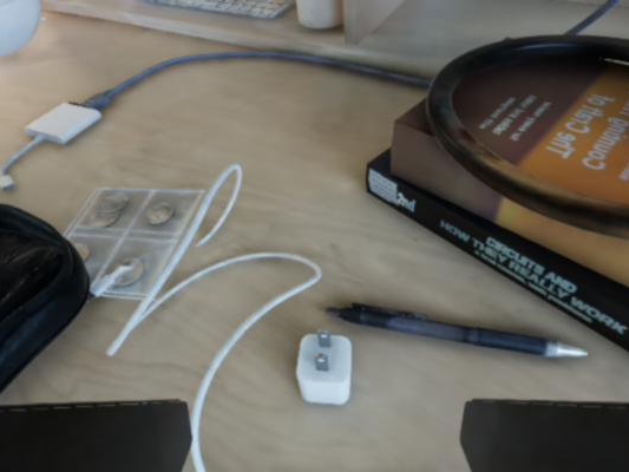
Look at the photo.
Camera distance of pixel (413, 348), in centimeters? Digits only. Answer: 22.9
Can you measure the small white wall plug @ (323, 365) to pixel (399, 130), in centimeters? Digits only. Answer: 15.7
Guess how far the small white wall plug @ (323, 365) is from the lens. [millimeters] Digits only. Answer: 190
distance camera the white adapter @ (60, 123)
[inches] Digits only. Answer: 16.5
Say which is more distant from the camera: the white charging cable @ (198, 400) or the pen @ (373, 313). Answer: pen
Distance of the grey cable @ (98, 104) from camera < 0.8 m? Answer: yep
